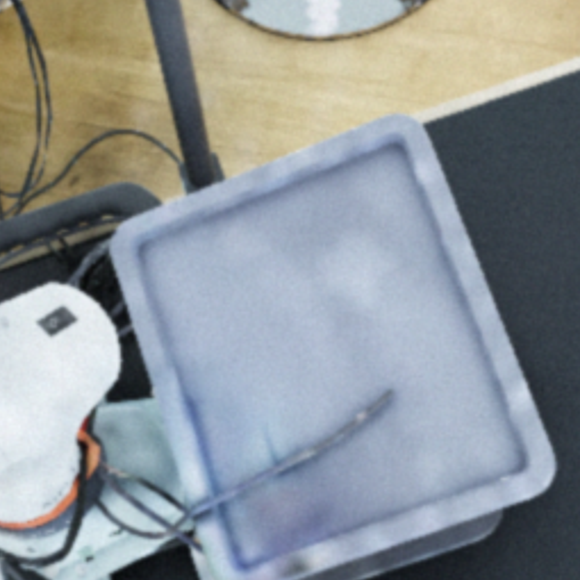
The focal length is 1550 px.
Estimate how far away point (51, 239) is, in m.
1.66
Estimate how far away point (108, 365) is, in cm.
119.6
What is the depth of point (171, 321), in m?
1.41
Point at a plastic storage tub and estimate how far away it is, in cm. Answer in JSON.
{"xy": [333, 276], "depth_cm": 138.1}
